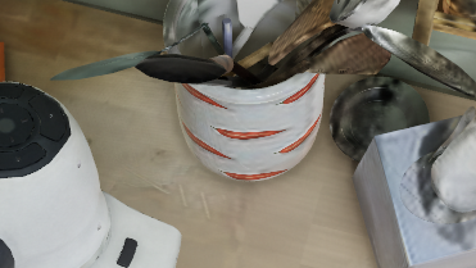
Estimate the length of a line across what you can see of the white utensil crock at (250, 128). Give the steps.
Actual size ≈ 12.5 cm
Edge pixels: (183, 134), (319, 123)
Apparent size = √((319 - 183)² + (134 - 123)²) = 136 px
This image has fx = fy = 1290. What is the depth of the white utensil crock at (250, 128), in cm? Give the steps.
Depth = focal length × actual size / apparent size = 1290 × 12.5 / 136 = 118.6 cm
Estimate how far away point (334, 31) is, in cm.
104.7
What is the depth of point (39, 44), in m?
1.284
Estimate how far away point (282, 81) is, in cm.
108.1
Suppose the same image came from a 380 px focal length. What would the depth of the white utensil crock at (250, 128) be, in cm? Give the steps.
Depth = focal length × actual size / apparent size = 380 × 12.5 / 136 = 34.9 cm
